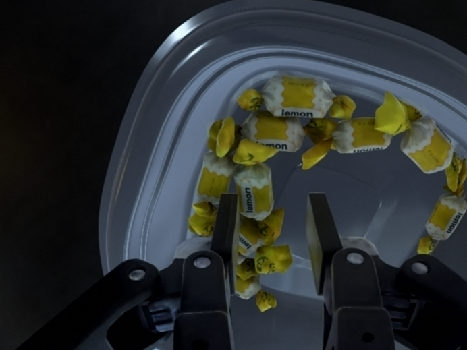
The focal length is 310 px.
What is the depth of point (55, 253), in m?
0.188
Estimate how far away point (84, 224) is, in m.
0.171
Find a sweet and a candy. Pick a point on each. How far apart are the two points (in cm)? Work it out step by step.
Sweet: pixel (260, 184), depth ≈ 13.0 cm
Candy: pixel (283, 87), depth ≈ 11.3 cm
Gap in the image plane ≈ 3.8 cm
Depth gap = 13.0 - 11.3 = 1.7 cm
Total distance = √(gap in the image plane² + depth gap²) = √(3.8² + 1.7²) = 4.2 cm
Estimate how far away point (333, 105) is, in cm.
11.9
